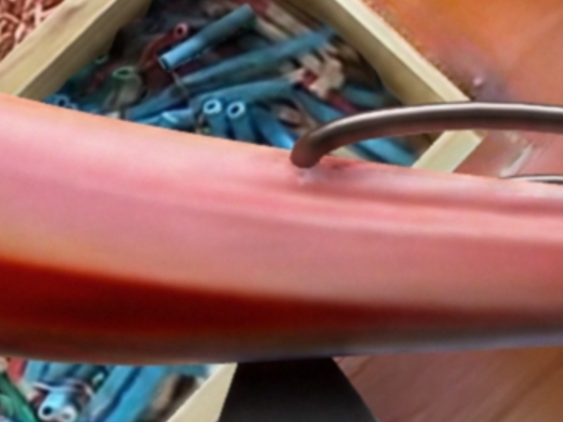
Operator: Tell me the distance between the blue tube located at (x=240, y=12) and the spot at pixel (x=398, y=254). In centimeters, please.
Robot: 15.5 centimeters
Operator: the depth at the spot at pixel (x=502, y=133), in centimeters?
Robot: 26.8 centimeters
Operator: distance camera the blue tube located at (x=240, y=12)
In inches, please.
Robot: 8.7 inches
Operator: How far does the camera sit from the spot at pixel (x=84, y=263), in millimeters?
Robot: 71 millimeters
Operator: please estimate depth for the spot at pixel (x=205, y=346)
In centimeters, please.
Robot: 7.3 centimeters
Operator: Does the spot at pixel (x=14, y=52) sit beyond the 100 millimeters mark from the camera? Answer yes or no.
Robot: yes
